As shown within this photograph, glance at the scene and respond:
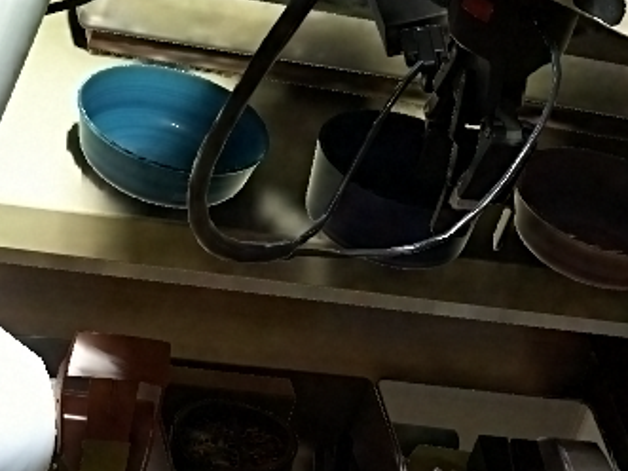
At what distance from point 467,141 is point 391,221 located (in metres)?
0.100

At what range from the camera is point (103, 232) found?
217.4 cm

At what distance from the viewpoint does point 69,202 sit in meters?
2.166

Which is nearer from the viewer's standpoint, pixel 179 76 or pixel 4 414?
pixel 4 414

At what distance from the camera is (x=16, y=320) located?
93.50 inches

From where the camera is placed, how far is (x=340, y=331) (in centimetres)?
243.2

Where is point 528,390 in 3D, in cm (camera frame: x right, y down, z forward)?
(14.3, 10.3, 249.0)

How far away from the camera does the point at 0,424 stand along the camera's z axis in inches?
58.11

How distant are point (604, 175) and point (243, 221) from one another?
24.8 centimetres

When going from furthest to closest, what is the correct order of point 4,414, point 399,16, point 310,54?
point 310,54, point 399,16, point 4,414

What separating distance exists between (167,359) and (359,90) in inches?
9.27

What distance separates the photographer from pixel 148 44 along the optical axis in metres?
2.320

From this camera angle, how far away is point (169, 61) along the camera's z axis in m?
2.329

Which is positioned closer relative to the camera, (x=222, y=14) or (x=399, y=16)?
(x=399, y=16)

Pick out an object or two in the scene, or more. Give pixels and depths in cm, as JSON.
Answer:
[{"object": "dark brown bowl", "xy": [556, 207], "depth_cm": 230.4}]

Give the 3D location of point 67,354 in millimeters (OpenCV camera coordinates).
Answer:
(-149, 72, 2249)

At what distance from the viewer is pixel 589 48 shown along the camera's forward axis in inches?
92.81

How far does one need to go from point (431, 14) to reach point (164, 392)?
0.377 metres
